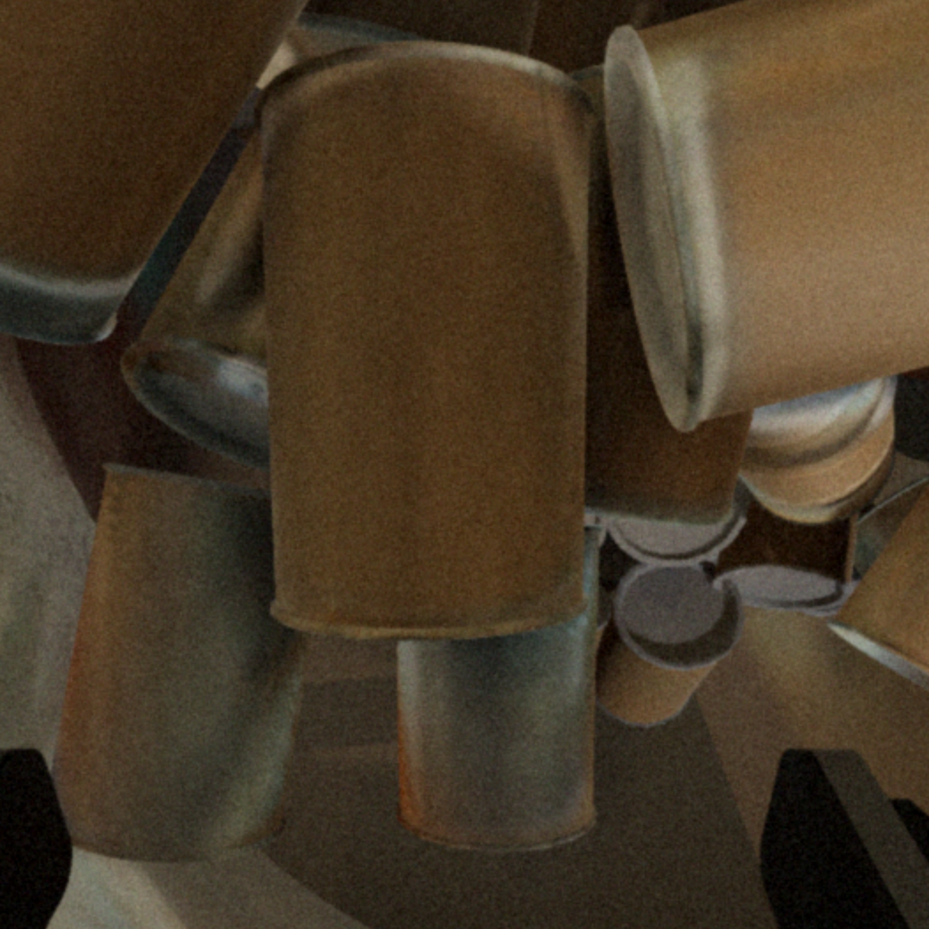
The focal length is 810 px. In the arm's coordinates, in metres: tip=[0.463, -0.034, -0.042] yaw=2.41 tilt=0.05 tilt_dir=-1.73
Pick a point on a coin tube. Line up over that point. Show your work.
Coin tube: at (394, 154)
Spot straight below the gripper: (437, 603)
Offset right in the image ~ -0.008 m
Offset up in the image ~ 0.070 m
Image right, in the arm's axes = (cos(yaw), sin(yaw)) = (cos(2.41), sin(2.41)) = (-0.744, 0.668)
Image up, in the arm's axes = (-sin(yaw), cos(yaw)) = (-0.668, -0.744)
Move = offset right * image right + offset up * image up = -0.008 * (-0.744, 0.668) + 0.070 * (-0.668, -0.744) = (-0.041, -0.057) m
Goal = tip + move = (0.463, -0.034) + (-0.041, -0.057) = (0.422, -0.091) m
Length of the move = sqrt((-0.041)**2 + (-0.057)**2) = 0.070 m
Lined up before the move (within 0.02 m)? 0.070 >= 0.02, so no
